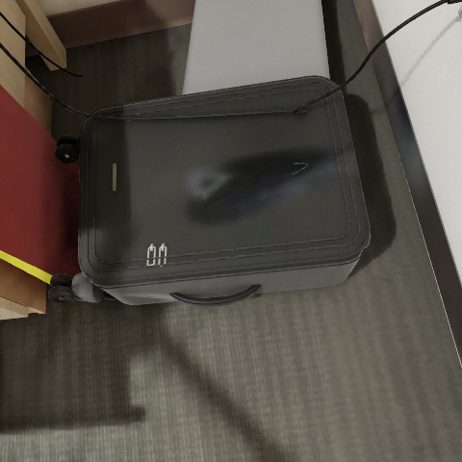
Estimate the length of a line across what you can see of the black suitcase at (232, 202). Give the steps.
Actual span ≈ 50.1 cm
Edges: (79, 219), (362, 189)
Span in pixels = √((362 − 79)² + (219 − 189)²) = 285 px
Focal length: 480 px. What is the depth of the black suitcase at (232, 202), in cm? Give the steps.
Depth = focal length × actual span / span in pixels = 480 × 50.1 / 285 = 84.4 cm
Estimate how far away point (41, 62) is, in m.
1.287
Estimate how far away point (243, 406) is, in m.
0.926
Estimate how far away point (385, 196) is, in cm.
102.0
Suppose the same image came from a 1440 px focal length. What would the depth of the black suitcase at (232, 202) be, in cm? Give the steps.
Depth = focal length × actual span / span in pixels = 1440 × 50.1 / 285 = 253.1 cm
